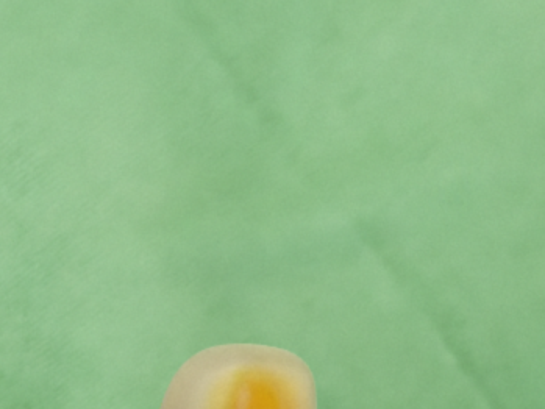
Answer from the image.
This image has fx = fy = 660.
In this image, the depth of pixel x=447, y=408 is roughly 210 mm.
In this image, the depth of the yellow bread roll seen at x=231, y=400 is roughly 117 mm.
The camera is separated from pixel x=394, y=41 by 207 mm.
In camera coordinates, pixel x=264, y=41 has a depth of 203 mm.
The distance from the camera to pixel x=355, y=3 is 206 mm.
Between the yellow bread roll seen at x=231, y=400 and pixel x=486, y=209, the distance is 124 mm.
